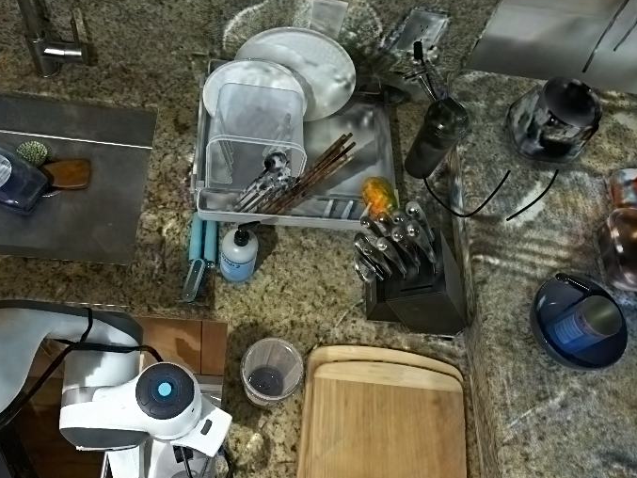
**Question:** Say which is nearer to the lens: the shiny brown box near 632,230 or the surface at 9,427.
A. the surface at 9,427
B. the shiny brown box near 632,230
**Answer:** B.

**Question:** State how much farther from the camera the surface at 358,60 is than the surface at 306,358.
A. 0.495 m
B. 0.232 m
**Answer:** B.

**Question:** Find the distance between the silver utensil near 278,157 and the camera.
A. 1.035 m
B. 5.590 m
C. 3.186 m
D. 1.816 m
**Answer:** A.

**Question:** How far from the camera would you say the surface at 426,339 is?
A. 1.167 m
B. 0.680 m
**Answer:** A.

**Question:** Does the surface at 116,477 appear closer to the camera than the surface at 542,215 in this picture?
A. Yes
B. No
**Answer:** A.

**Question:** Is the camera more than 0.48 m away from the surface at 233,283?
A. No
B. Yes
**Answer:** B.

